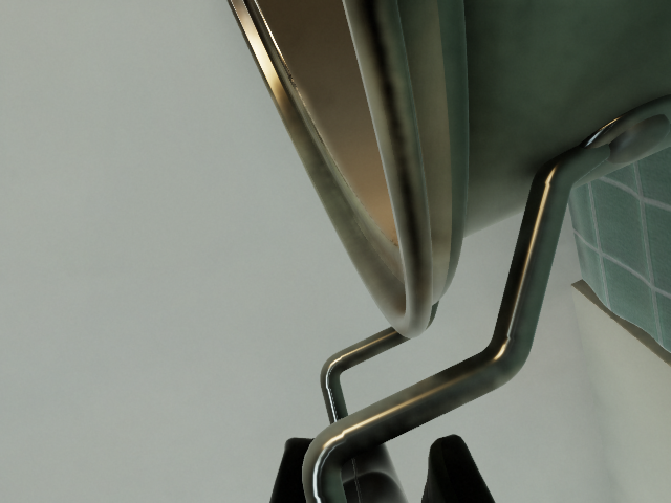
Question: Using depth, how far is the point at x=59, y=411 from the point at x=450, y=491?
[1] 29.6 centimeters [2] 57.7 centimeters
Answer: 1

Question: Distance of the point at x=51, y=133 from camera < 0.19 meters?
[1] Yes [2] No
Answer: 2

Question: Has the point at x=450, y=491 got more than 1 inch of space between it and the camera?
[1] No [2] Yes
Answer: 2

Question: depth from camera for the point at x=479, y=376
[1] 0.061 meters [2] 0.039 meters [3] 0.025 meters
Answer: 1

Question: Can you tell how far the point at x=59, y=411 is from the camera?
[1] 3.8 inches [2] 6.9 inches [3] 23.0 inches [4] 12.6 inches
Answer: 4

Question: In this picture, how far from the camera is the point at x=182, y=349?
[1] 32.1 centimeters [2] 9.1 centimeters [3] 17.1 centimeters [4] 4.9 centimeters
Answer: 1

